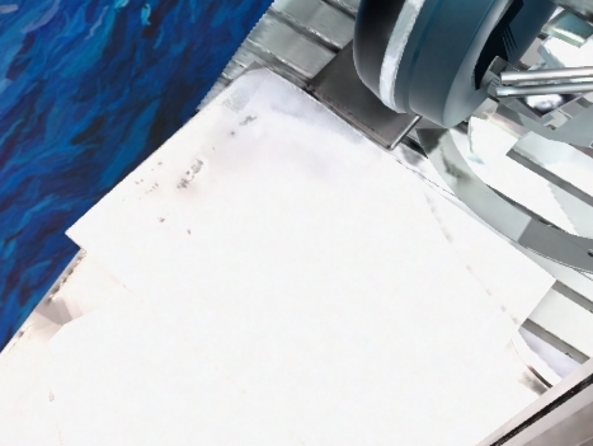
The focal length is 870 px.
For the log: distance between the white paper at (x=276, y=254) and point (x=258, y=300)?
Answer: approx. 38 millimetres
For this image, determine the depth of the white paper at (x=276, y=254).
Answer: approx. 637 millimetres
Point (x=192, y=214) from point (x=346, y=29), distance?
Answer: approx. 216 millimetres
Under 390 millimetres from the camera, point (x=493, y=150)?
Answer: nope
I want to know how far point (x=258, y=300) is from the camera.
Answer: approx. 621 millimetres
